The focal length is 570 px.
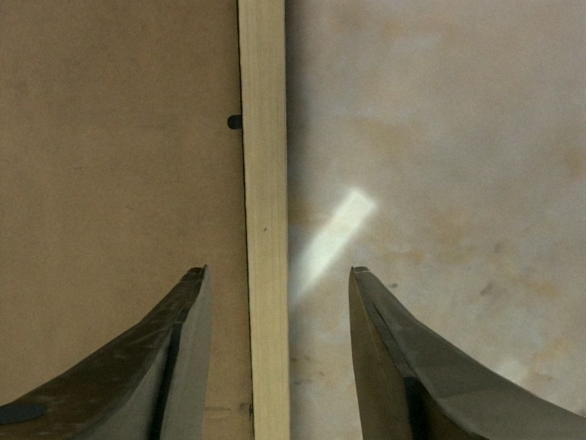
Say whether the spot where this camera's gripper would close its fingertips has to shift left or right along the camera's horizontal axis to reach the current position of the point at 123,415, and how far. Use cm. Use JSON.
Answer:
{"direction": "left", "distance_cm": 2.0}

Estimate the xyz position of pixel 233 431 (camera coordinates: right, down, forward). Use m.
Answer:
(-0.026, 0.093, 0.251)

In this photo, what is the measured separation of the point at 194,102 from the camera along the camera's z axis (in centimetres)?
20.6

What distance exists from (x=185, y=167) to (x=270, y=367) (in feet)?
0.29

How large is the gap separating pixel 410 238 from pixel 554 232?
62mm

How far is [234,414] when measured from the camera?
248 millimetres

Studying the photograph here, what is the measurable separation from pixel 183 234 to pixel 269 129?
5.4 cm

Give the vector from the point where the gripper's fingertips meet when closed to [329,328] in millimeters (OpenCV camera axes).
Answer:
(19, 38, 108)

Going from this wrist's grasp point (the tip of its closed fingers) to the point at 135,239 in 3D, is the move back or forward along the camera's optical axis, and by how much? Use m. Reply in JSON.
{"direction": "forward", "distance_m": 0.079}

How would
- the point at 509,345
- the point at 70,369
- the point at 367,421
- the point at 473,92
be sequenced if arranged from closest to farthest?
the point at 70,369, the point at 367,421, the point at 473,92, the point at 509,345

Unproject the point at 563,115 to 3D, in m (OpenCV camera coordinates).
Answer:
(0.108, -0.042, 0.227)

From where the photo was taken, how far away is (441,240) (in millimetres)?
240

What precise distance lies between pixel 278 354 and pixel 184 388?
0.407 feet

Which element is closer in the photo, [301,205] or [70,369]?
[70,369]

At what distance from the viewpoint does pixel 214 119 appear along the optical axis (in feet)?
0.68

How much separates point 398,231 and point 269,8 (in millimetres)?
103

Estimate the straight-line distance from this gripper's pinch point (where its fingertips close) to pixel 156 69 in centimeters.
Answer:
9.8

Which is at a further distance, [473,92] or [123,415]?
[473,92]

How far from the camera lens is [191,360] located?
0.12 meters

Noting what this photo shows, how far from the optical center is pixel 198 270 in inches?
5.61

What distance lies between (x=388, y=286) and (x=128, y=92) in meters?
0.13

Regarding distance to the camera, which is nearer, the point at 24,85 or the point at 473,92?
the point at 24,85

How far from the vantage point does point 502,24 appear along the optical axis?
8.47 inches

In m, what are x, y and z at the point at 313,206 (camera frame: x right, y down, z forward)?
(0.008, -0.005, 0.232)

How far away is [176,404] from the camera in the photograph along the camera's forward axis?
103mm

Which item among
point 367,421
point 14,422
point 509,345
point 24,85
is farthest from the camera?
point 509,345

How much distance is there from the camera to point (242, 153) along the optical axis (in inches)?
8.39
